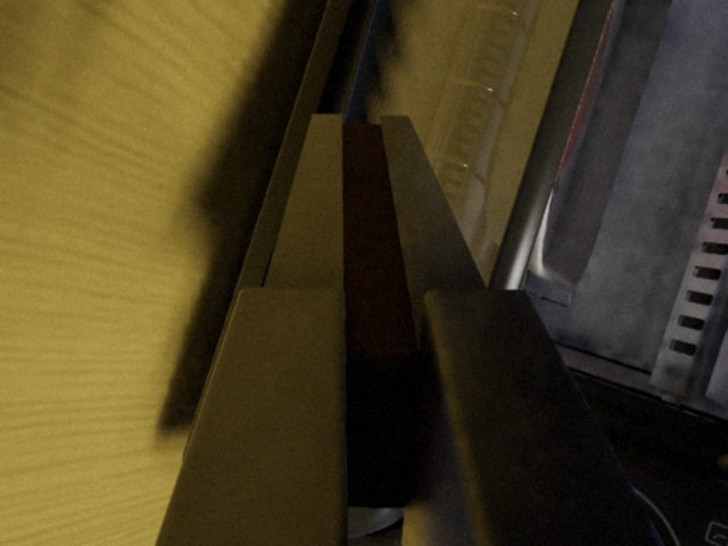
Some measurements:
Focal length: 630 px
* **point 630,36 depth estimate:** 28.9 cm
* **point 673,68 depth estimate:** 39.8 cm
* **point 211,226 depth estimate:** 22.0 cm
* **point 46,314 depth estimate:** 17.0 cm
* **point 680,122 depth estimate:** 39.2 cm
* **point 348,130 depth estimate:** 7.6 cm
